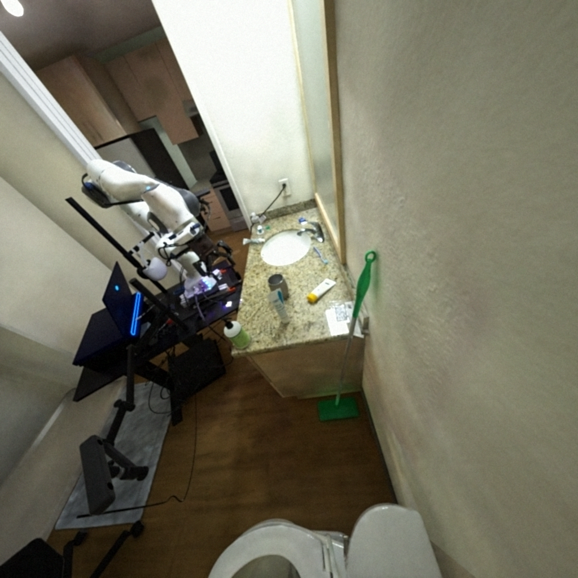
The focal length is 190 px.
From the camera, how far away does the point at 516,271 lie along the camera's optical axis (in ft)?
0.53

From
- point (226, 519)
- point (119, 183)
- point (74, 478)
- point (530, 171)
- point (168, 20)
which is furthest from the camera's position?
point (74, 478)

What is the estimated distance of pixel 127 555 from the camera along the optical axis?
1060mm

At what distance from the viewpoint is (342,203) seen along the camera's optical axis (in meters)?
0.71

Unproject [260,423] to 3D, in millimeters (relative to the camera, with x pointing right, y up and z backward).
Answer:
(-199, -935, -1345)

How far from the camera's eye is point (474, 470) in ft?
0.90

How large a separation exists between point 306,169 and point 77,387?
6.261ft

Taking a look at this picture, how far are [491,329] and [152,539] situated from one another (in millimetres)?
1892

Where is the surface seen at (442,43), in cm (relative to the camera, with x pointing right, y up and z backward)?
(14.6, 23.4, -18.4)

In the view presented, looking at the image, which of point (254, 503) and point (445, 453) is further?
point (254, 503)

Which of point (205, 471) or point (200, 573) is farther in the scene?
point (205, 471)

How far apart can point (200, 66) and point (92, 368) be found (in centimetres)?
171.9

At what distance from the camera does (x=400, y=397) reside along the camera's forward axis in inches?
20.95

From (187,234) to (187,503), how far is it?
157.9 centimetres

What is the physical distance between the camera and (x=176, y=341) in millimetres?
1087

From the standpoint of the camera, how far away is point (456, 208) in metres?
0.21

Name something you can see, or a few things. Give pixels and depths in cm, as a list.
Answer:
- green soap pump bottle (241, 342): 78.0 cm
- black computer (121, 308): 106.3 cm
- toilet seat (283, 543): 69.3 cm

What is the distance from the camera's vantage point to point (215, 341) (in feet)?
6.09
